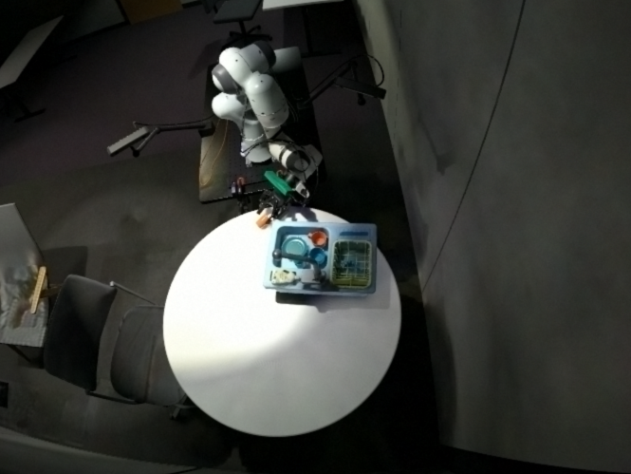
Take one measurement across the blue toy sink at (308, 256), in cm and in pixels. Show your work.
Real size ≈ 39.2 cm
Edge pixels: (266, 255), (376, 259)
Size in the image = √((376 - 266)² + (259 - 255)²) = 110 px
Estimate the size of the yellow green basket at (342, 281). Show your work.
Real size ≈ 14.0 cm
Edge pixels: (331, 263), (371, 265)
Size in the image = √((371 - 331)² + (265 - 263)²) = 40 px
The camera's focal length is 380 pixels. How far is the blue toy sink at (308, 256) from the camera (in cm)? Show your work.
Distance from the camera = focal length × real size / size in the image = 380 × 39.2 / 110 = 135.4 cm
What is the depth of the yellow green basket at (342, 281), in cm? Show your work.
Distance from the camera = focal length × real size / size in the image = 380 × 14.0 / 40 = 133.0 cm
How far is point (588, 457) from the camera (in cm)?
50.6
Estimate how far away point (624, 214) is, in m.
0.47
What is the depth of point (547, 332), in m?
0.76
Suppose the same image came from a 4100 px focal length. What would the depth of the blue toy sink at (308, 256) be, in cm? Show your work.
Distance from the camera = focal length × real size / size in the image = 4100 × 39.2 / 110 = 1461.1 cm
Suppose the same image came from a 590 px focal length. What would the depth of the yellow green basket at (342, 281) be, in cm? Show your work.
Distance from the camera = focal length × real size / size in the image = 590 × 14.0 / 40 = 206.5 cm
